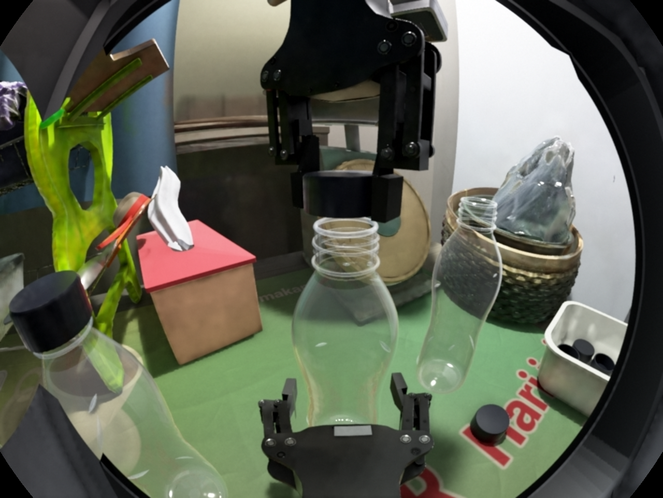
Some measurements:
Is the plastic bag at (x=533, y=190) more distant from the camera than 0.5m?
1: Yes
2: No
2
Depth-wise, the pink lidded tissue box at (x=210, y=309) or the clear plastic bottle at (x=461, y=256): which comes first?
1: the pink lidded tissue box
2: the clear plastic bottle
2
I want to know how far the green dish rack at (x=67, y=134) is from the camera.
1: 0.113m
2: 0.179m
2
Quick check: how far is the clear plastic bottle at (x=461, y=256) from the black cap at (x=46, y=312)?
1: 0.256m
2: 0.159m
1
